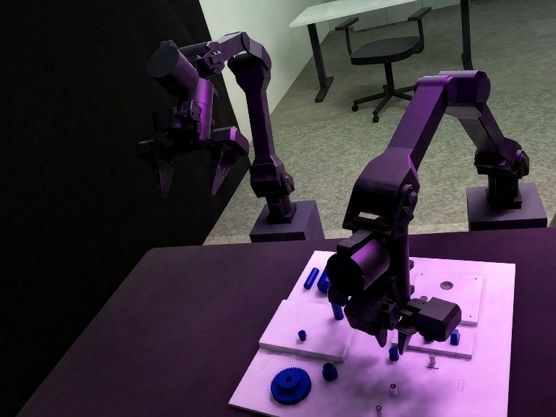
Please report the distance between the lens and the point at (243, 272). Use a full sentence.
The distance between the lens and the point at (243, 272) is 100.9 cm.
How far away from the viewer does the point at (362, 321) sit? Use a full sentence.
From where the picture was taken, the point at (362, 321) is about 60.2 cm away.
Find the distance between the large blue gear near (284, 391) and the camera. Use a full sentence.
From the viewpoint of this photo, the large blue gear near (284, 391) is 69.8 cm away.
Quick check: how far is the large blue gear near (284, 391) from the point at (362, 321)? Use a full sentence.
The estimated distance from the point at (362, 321) to the large blue gear near (284, 391) is 18.9 cm.
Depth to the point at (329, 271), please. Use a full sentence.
Looking through the camera, the point at (329, 271) is about 58.4 cm away.
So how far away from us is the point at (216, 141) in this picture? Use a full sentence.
Looking through the camera, the point at (216, 141) is about 71.5 cm away.
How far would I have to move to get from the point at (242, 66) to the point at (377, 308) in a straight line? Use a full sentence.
The straight-line distance between the point at (242, 66) and the point at (377, 308) is 64.6 cm.
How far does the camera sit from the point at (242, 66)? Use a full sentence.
The distance from the camera to the point at (242, 66) is 102.8 cm.
